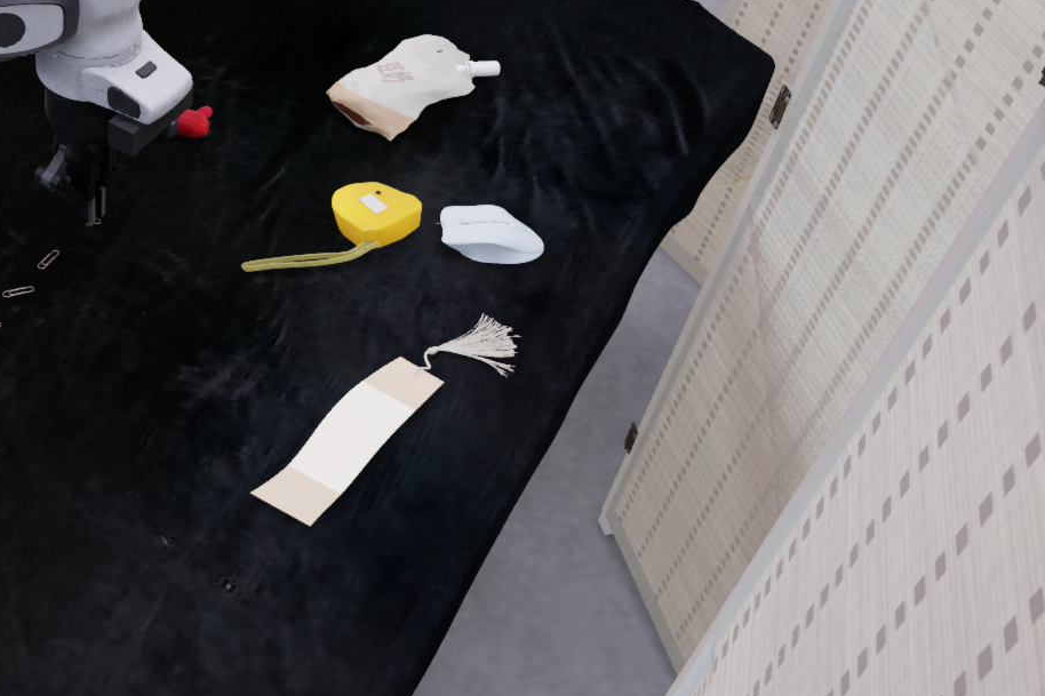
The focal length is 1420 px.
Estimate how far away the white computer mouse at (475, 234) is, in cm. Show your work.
Actual size ≈ 10.1 cm
Opposite edges: (442, 234), (536, 234)
Size in pixels = 536 - 442 = 94 px
Distance = focal length * actual size / size in pixels = 1420 * 10.1 / 94 = 152.6 cm
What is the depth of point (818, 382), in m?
1.568
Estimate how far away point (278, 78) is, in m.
1.582
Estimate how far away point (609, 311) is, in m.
1.415
